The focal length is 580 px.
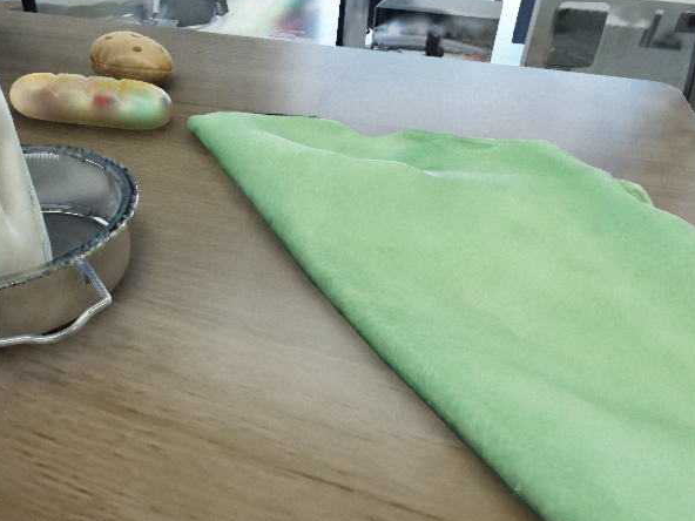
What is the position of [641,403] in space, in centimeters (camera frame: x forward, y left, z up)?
(18.8, -8.6, -4.2)

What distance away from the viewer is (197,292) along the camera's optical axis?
21.3 centimetres

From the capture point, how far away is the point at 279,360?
0.623 feet

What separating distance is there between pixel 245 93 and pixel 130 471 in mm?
284

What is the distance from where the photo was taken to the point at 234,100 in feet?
1.211

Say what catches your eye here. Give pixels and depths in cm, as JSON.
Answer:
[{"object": "green cloth", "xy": [685, 481], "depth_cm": 16.0}, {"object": "toy loaf", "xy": [117, 113], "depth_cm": 31.3}]

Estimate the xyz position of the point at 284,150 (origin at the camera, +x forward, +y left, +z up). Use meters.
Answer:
(0.259, 0.029, 0.050)

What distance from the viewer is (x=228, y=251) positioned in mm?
236

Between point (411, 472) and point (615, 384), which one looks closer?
point (411, 472)

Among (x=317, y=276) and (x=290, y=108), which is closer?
(x=317, y=276)

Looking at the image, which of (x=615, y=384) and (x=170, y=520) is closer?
(x=170, y=520)

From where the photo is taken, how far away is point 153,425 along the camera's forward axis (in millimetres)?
164

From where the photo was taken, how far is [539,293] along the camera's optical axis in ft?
0.747

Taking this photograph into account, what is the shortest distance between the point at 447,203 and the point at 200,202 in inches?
4.36

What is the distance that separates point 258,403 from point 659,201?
22.5cm

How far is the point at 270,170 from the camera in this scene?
0.844 feet

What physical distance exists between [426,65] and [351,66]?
0.188 feet

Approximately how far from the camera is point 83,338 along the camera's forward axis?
0.189 m
